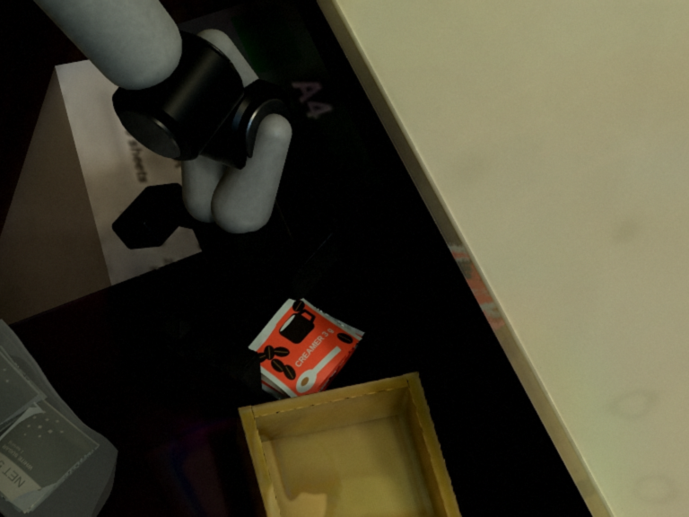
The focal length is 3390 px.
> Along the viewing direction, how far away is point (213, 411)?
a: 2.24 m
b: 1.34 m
a
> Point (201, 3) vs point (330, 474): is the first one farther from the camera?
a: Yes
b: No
a
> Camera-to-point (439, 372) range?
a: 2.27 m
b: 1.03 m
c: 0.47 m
a
